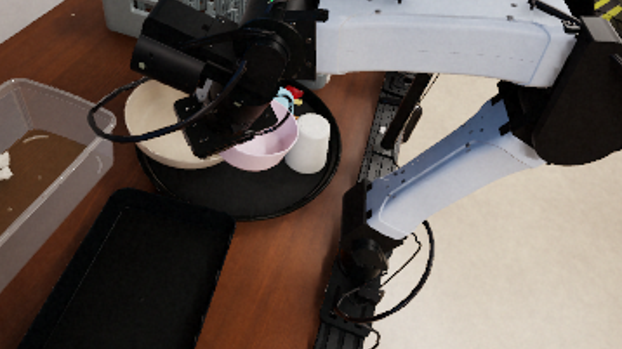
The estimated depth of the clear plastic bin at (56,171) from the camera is 64.9 centimetres.
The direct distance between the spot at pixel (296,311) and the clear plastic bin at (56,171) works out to 42.3 centimetres.
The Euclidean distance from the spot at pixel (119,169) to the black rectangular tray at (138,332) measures 26.4 centimetres.
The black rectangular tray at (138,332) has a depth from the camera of 54.4 centimetres.
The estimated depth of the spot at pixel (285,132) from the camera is 60.5 centimetres.
